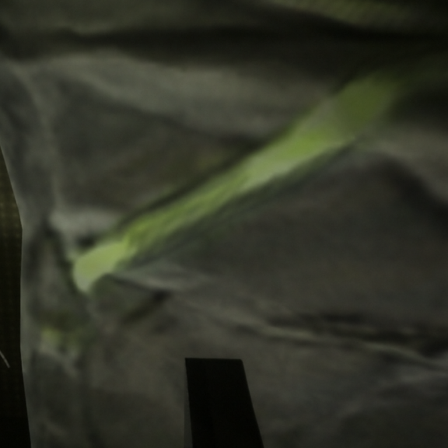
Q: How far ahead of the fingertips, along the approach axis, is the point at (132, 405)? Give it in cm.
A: 9.3 cm
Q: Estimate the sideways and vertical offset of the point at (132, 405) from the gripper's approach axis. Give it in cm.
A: 0.3 cm right; 5.3 cm down
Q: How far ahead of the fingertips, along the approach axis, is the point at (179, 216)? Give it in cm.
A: 7.5 cm
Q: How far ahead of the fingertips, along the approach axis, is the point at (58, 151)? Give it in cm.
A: 8.5 cm
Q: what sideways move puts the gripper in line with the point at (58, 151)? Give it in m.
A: 0.014 m left
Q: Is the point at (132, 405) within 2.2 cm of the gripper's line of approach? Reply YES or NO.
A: NO
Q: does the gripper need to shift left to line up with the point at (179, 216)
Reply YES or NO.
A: NO
